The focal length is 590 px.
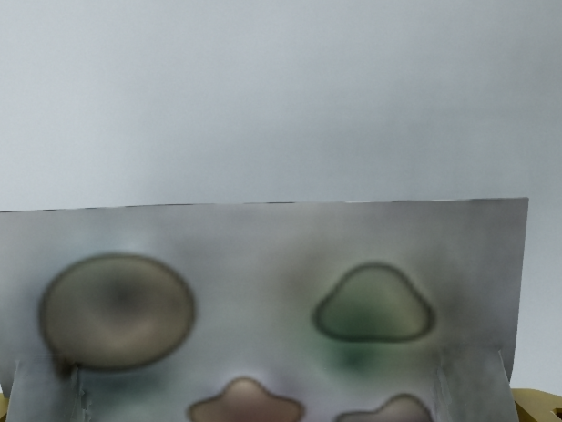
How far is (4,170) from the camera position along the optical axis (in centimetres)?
13.8

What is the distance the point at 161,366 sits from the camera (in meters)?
0.09

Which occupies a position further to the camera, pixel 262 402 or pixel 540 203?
pixel 540 203

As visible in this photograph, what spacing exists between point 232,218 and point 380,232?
0.02 meters

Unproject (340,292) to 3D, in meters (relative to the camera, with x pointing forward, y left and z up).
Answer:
(0.083, -0.008, -0.011)

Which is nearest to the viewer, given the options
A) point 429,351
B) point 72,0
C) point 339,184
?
point 429,351

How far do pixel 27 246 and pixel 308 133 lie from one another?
0.243 ft

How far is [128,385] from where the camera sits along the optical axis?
0.287ft

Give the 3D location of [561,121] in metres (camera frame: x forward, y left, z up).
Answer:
(0.138, -0.063, 0.020)

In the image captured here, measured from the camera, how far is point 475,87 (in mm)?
133

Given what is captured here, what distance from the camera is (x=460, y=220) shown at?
0.08m

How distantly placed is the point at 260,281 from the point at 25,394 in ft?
0.12

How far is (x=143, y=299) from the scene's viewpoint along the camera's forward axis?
8.3 cm

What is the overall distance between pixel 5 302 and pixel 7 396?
0.02 m

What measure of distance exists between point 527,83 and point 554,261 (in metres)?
0.05

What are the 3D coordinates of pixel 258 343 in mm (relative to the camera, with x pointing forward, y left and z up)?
(86, 3, -19)

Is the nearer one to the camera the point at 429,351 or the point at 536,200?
the point at 429,351

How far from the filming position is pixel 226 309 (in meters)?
0.08

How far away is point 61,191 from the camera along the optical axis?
0.14 metres

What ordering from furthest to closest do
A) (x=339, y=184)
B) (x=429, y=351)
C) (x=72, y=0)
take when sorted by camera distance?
(x=339, y=184) → (x=72, y=0) → (x=429, y=351)

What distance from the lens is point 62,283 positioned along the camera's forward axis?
81mm

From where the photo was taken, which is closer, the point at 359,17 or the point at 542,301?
the point at 359,17
